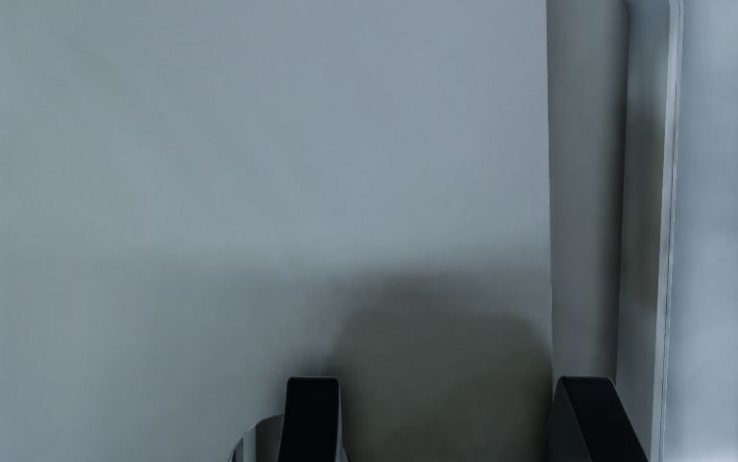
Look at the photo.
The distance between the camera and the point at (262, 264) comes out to 9.5 centimetres.
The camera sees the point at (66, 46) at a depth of 9.7 centimetres.
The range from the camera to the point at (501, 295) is 9.5 centimetres.
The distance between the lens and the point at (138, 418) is 9.4 centimetres.
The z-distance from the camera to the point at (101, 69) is 9.7 centimetres.
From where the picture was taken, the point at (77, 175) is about 9.6 centimetres away.
